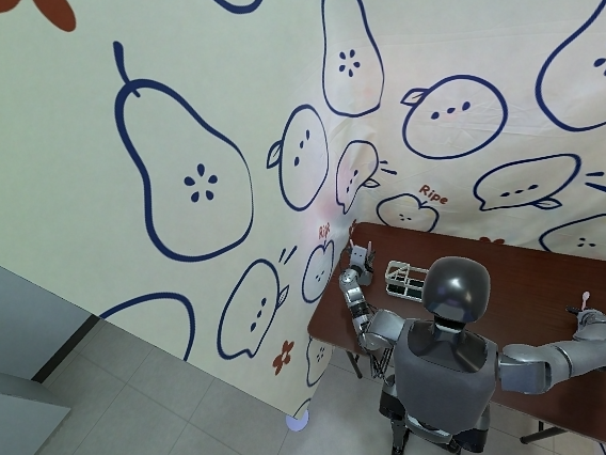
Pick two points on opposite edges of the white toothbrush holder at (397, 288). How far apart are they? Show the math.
Physical size ≈ 13.1 cm
Edges: (401, 296), (409, 263)
Size in the image = √((409 − 401)² + (296 − 263)²) = 34 px
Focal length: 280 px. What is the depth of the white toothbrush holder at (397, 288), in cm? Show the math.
Distance = focal length × physical size / size in the image = 280 × 13.1 / 34 = 107.9 cm
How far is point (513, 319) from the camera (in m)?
0.935
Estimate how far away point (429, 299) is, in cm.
48.3
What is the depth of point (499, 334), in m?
0.915
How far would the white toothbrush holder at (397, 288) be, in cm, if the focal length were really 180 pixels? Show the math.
Distance = focal length × physical size / size in the image = 180 × 13.1 / 34 = 69.4 cm
